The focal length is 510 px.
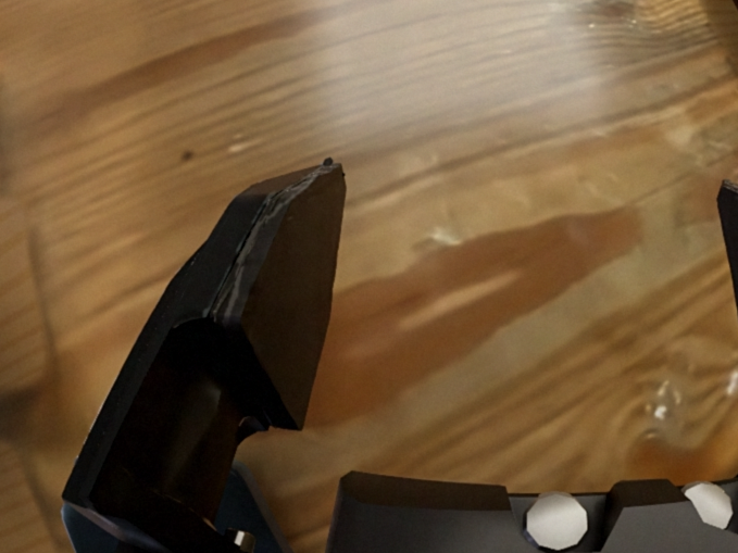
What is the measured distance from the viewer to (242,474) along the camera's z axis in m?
0.126

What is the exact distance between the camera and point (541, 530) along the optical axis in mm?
27

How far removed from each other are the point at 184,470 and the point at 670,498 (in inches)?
2.05

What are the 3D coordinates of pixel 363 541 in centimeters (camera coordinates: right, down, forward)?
(-0.1, 1.4, 2.4)

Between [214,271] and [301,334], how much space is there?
0.020 metres

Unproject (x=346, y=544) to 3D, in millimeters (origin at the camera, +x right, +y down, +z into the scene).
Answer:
(-2, 14, 25)

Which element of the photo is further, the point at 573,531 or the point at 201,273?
the point at 201,273

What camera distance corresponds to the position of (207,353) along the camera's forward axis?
0.064 metres

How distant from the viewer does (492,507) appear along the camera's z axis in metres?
0.025

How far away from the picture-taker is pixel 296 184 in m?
0.084

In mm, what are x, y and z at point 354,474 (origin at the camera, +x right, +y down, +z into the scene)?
(-1, 12, 30)

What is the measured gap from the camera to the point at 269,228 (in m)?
0.072

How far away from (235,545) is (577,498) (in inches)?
1.96

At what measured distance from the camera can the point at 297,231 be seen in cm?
7.9

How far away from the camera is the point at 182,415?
60 mm

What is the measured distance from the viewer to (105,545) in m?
0.118

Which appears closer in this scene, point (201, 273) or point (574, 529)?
point (574, 529)

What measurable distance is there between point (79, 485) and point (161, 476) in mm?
11
